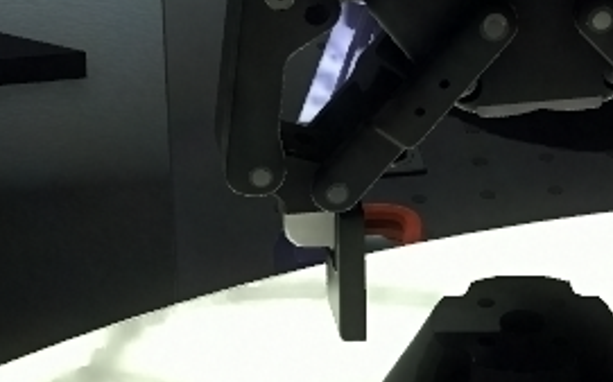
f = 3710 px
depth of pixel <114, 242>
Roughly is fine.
5 feet
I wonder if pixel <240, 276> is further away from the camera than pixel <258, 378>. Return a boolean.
true
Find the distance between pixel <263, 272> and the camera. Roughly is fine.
4 feet
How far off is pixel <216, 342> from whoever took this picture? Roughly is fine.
3 feet
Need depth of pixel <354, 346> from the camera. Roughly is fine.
3 feet
